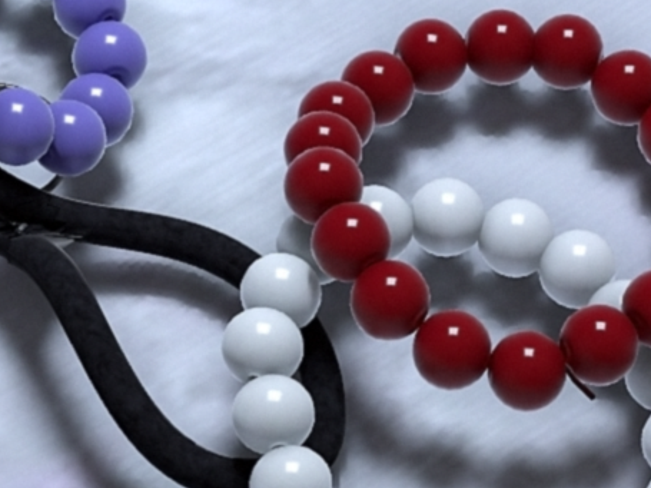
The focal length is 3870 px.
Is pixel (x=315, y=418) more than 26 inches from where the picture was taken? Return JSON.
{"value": false}

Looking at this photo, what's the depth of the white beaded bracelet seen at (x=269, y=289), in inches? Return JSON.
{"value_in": 19.1}

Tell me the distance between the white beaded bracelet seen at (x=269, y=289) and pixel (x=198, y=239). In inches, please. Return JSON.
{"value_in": 0.8}

